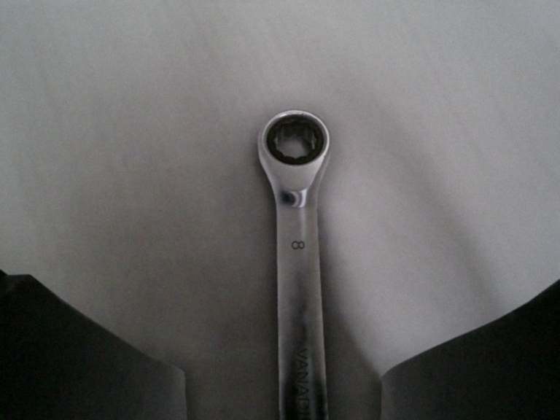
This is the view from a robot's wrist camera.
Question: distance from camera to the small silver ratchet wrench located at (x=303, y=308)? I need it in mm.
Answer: 94 mm

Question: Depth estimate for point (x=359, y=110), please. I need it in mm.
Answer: 122 mm

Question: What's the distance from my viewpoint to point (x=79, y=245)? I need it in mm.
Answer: 112 mm

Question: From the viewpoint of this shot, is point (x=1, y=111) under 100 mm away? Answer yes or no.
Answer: No

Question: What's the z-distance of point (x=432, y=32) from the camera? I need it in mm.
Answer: 129 mm

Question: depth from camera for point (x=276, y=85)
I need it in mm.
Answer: 125 mm

